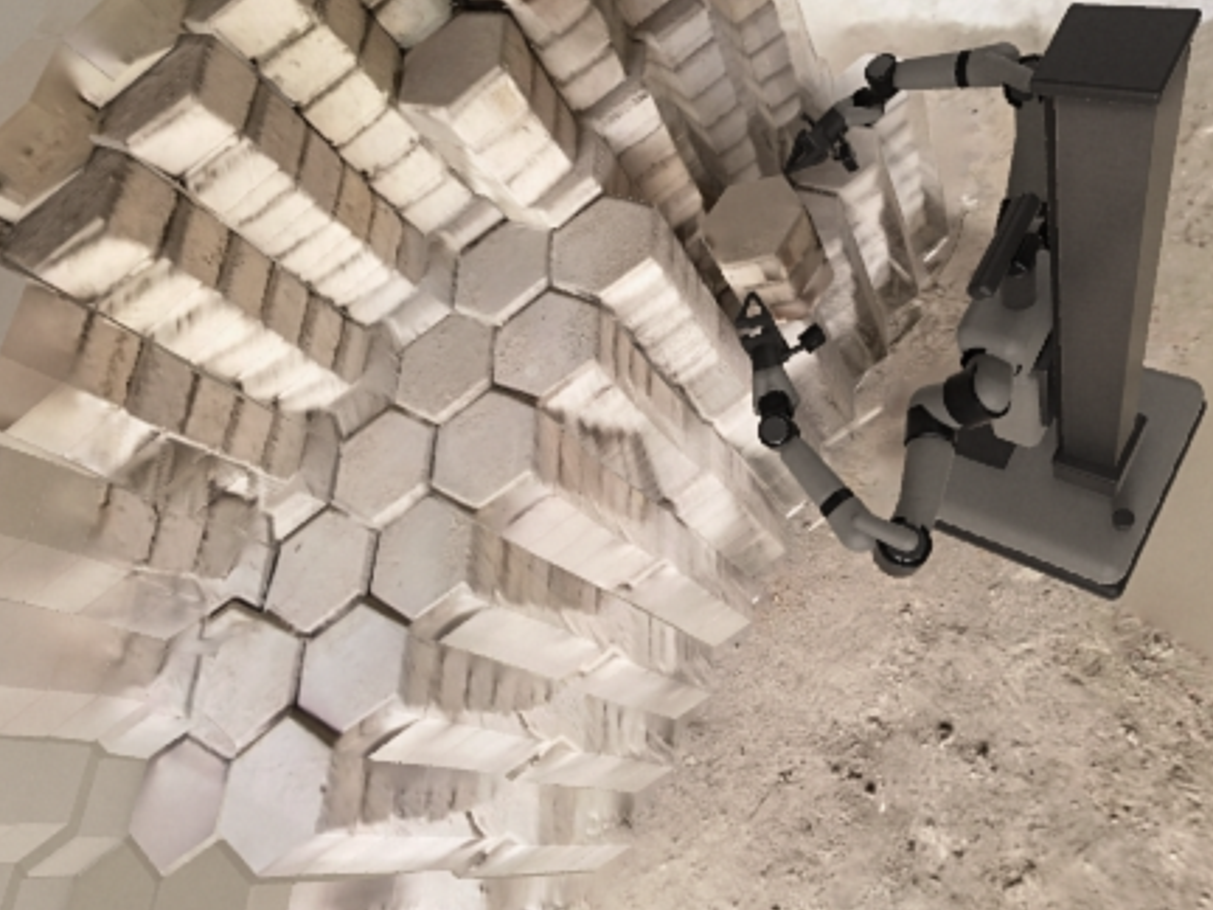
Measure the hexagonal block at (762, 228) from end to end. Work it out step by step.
Physical span ≈ 19.7 cm
Endpoints: (713, 259), (802, 204)
Apparent span = √((802 − 713)² + (259 − 204)²) = 105 px
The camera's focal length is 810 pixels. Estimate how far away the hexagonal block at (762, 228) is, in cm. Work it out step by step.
Distance from the camera = focal length × physical span ÷ apparent span = 810 × 19.7 ÷ 105 = 152.0 cm
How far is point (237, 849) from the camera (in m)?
1.189
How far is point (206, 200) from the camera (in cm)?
113.7
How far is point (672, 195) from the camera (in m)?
1.611
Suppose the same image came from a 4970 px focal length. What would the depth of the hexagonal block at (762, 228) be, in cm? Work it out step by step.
Distance from the camera = focal length × physical span ÷ apparent span = 4970 × 19.7 ÷ 105 = 932.5 cm
